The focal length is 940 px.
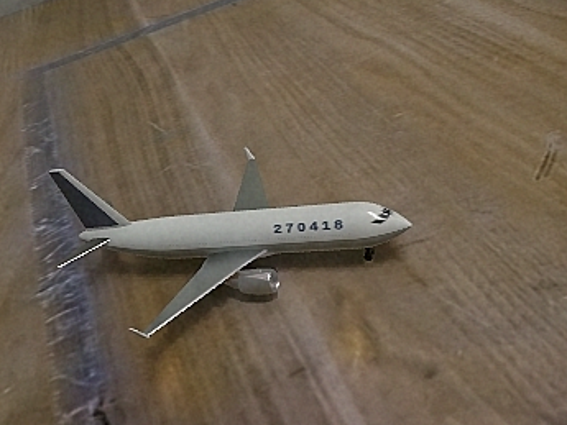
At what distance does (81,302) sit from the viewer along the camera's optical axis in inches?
15.21

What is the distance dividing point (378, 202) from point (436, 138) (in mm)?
53

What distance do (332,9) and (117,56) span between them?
0.160 metres

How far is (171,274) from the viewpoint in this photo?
1.267ft

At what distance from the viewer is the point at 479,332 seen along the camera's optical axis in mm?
306

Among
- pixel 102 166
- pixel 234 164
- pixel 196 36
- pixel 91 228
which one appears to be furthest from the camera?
pixel 196 36

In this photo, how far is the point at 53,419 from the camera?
0.325 m

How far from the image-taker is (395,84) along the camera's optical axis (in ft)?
1.601

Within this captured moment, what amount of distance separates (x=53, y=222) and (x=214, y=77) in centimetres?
15.9

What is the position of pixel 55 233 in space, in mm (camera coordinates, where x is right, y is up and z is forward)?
(-110, -10, 448)

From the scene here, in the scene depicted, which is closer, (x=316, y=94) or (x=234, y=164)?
(x=234, y=164)

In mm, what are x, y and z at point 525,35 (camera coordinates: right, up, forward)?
(124, 92, 496)

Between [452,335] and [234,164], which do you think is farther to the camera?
[234,164]

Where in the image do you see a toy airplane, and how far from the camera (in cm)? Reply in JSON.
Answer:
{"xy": [275, 230], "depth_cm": 35.5}

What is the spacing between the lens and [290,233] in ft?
1.158

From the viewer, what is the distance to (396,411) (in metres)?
0.286

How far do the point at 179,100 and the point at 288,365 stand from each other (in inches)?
10.70

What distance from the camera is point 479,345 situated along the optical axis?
30.1 cm
